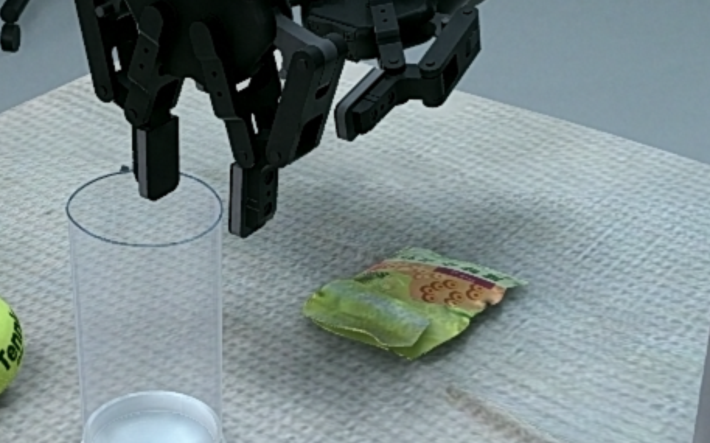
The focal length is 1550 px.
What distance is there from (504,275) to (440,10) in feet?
0.643

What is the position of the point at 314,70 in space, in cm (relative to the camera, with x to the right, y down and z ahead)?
(-1.6, -6.2, 63.2)

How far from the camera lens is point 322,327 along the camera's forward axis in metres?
0.918

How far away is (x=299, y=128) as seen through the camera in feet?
2.137

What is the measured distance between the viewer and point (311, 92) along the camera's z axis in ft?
2.105

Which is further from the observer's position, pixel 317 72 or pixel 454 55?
pixel 454 55

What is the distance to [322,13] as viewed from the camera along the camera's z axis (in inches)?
32.98

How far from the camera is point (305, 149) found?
0.670m

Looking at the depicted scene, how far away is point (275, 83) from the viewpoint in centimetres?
68.2

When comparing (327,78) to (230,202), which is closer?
(327,78)

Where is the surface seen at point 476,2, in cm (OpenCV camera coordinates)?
(7.0, -12.7, 90.4)

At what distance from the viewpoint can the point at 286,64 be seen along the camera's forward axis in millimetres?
650

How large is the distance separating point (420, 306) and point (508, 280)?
0.075 meters

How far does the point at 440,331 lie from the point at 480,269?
85 mm

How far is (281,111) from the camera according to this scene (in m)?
0.651

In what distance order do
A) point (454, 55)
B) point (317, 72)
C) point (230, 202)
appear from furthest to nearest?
point (454, 55)
point (230, 202)
point (317, 72)

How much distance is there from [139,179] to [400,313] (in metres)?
0.232
